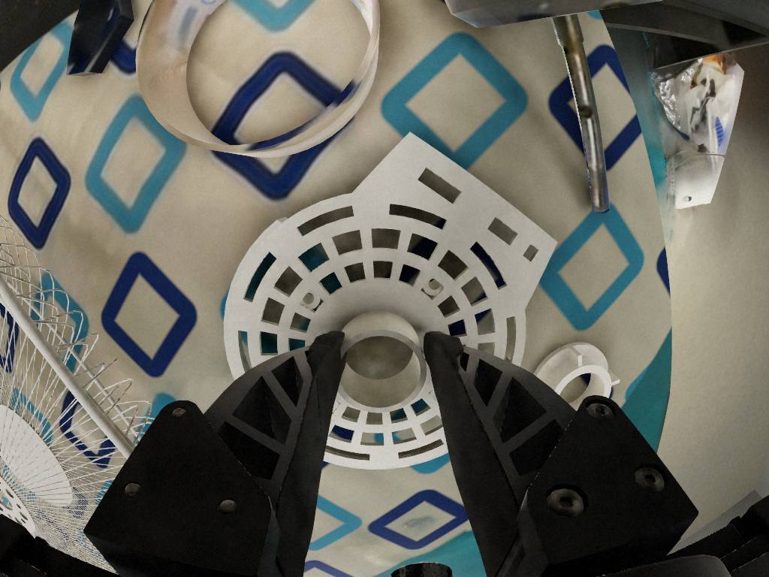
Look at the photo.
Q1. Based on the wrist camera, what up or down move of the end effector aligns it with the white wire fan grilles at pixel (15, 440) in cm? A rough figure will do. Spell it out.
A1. down: ten centimetres

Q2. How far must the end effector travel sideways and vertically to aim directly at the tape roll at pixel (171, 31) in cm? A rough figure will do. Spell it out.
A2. left: eight centimetres; up: twelve centimetres

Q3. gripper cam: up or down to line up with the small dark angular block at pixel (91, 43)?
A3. up

